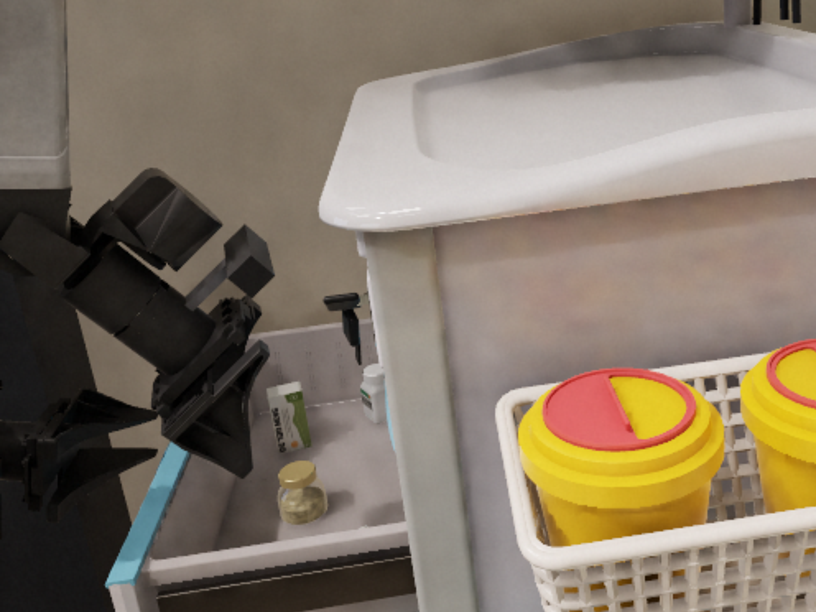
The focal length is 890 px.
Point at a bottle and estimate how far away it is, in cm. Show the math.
Location: (300, 507)
Edge pixels: (280, 509), (325, 496)
Apparent size = sqrt((325 - 280)^2 + (509 - 496)^2) = 47 px
Physical size ≈ 4.6 cm
Distance from the camera = focal length * physical size / apparent size = 890 * 4.6 / 47 = 87.1 cm
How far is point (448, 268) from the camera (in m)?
0.61
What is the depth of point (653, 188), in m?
0.57
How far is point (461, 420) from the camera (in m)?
0.64
